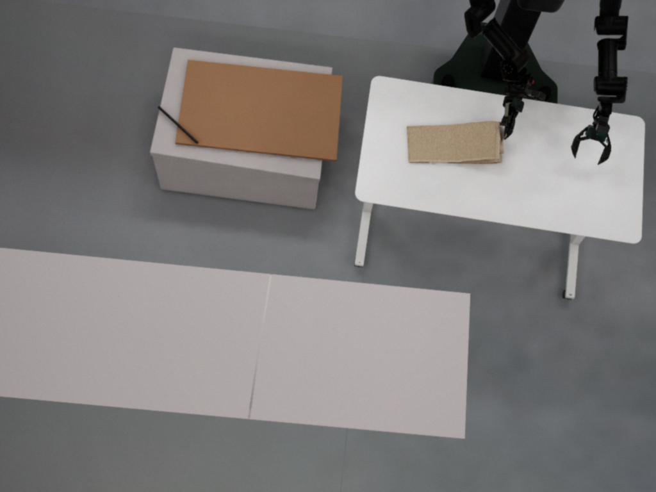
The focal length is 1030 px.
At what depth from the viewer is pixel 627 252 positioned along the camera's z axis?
199.79 inches

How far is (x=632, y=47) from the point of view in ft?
18.06

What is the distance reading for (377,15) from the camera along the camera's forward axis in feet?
17.96

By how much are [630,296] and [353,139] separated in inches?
61.46

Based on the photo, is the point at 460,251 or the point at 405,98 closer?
the point at 405,98

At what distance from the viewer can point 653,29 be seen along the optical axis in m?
5.55

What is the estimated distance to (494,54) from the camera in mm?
4803

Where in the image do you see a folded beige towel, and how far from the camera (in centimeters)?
(429, 142), 432.0 centimeters

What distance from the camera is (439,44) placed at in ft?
17.83

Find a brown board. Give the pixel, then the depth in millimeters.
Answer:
(231, 91), 4786 millimeters

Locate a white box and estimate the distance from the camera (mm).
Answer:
(241, 179), 4805 mm

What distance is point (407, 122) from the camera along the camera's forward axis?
4.37m

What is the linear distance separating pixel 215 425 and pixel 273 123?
4.582 ft

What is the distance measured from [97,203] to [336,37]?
152.3cm

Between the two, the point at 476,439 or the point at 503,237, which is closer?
the point at 476,439

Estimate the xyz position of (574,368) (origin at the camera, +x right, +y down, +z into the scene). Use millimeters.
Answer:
(1158, 577, 4844)

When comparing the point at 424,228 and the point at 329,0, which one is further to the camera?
the point at 329,0

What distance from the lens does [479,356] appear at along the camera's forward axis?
15.866ft

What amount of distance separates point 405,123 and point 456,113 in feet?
0.75

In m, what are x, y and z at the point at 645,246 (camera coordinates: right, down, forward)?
(1.568, 0.005, 5.092)
